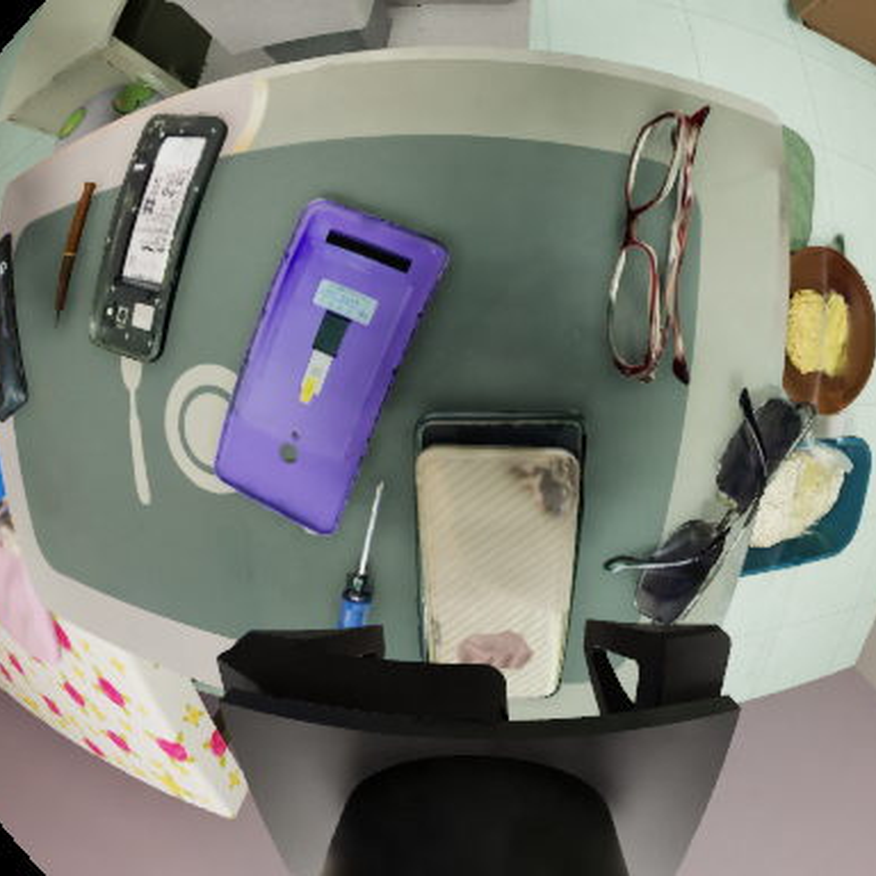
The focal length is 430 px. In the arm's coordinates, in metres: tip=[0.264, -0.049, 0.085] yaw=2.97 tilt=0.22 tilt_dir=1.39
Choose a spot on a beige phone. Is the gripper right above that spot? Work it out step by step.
Beige phone: at (503, 546)
Going straight down, the gripper lands at: (484, 603)
Offset right in the picture ≈ 0.009 m
Offset up in the picture ≈ 0.031 m
Picture right, in the arm's axes = (cos(yaw), sin(yaw)) = (cos(2.97), sin(2.97)) = (-0.985, 0.171)
Picture up, in the arm's axes = (-sin(yaw), cos(yaw)) = (-0.171, -0.985)
Move = offset right × picture right + offset up × picture up = 0.009 × (-0.985, 0.171) + 0.031 × (-0.171, -0.985) = (-0.014, -0.029) m
Goal = tip + move = (0.264, -0.049) + (-0.014, -0.029) = (0.250, -0.078) m
Length of the move = √((-0.014)² + (-0.029)²) = 0.032 m
Lined up (within 0.02 m)? 0.032 ≥ 0.02, so no
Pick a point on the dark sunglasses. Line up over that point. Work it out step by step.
Dark sunglasses: at (781, 432)
Going straight down, the gripper lands at: (484, 603)
Offset right in the picture ≈ 0.154 m
Offset up in the picture ≈ 0.079 m
Picture right, in the arm's axes = (cos(yaw), sin(yaw)) = (cos(2.97), sin(2.97)) = (-0.985, 0.171)
Picture up, in the arm's axes = (-sin(yaw), cos(yaw)) = (-0.171, -0.985)
Move = offset right × picture right + offset up × picture up = 0.154 × (-0.985, 0.171) + 0.079 × (-0.171, -0.985) = (-0.165, -0.051) m
Goal = tip + move = (0.264, -0.049) + (-0.165, -0.051) = (0.099, -0.100) m
Length of the move = √((-0.165)² + (-0.051)²) = 0.173 m
Lined up to begin with (within 0.02 m)? 0.173 ≥ 0.02, so no
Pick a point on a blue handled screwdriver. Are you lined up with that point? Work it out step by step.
Blue handled screwdriver: at (357, 591)
Going straight down, the gripper lands at: (484, 603)
Offset right in the picture ≈ -0.064 m
Offset up in the picture ≈ -0.003 m
Picture right, in the arm's axes = (cos(yaw), sin(yaw)) = (cos(2.97), sin(2.97)) = (-0.985, 0.171)
Picture up, in the arm's axes = (-sin(yaw), cos(yaw)) = (-0.171, -0.985)
Move = offset right × picture right + offset up × picture up = -0.064 × (-0.985, 0.171) + (-0.003) × (-0.171, -0.985) = (0.064, -0.008) m
Goal = tip + move = (0.264, -0.049) + (0.064, -0.008) = (0.328, -0.057) m
Length of the move = √(0.064² + (-0.008)²) = 0.064 m
Lined up (within 0.02 m)? 0.064 ≥ 0.02, so no
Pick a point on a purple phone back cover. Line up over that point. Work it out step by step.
Purple phone back cover: at (322, 386)
Going straight down, the gripper lands at: (484, 603)
Offset right in the picture ≈ -0.074 m
Offset up in the picture ≈ 0.099 m
Picture right, in the arm's axes = (cos(yaw), sin(yaw)) = (cos(2.97), sin(2.97)) = (-0.985, 0.171)
Picture up, in the arm's axes = (-sin(yaw), cos(yaw)) = (-0.171, -0.985)
Move = offset right × picture right + offset up × picture up = -0.074 × (-0.985, 0.171) + 0.099 × (-0.171, -0.985) = (0.056, -0.110) m
Goal = tip + move = (0.264, -0.049) + (0.056, -0.110) = (0.320, -0.159) m
Length of the move = √(0.056² + (-0.110)²) = 0.123 m
Lined up to begin with (within 0.02 m)? 0.123 ≥ 0.02, so no
